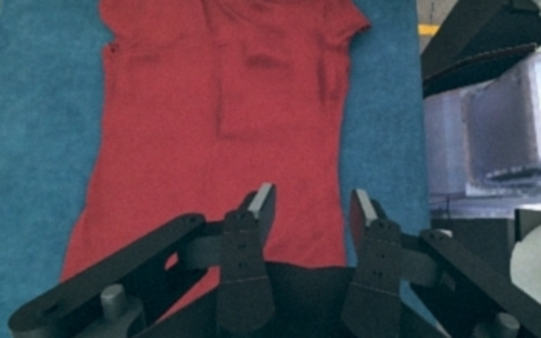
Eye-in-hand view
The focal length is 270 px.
Seen from the camera, the spot at pixel 457,232 lies at a depth of 0.487 m.
The Euclidean distance from the spot at pixel 457,232 to the spot at pixel 464,284 measures 0.518 m.
The camera is separated from the spot at pixel 102,329 by 0.075 m.
Checking the spot at pixel 463,326 against the spot at pixel 191,249, the one with less depth is the spot at pixel 463,326.
The spot at pixel 534,97 is farther from the camera than the spot at pixel 117,260 by 0.292 m.
